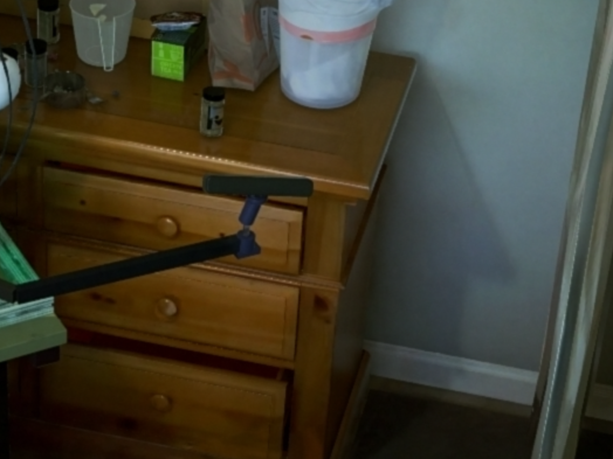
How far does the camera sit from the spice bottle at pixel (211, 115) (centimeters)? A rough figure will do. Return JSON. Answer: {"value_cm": 391}
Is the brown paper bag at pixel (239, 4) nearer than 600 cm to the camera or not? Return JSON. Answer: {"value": true}
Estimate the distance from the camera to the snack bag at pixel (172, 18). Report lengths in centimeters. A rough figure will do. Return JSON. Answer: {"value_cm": 408}
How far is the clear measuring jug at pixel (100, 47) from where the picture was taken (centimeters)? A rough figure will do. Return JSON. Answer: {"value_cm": 409}
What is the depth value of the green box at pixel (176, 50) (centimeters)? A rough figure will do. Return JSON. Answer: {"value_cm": 407}
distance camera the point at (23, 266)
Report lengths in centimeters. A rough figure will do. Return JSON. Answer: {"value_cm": 367}
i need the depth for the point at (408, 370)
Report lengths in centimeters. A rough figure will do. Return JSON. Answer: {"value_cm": 475}
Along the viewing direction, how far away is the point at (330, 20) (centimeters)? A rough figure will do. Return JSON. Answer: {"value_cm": 391}
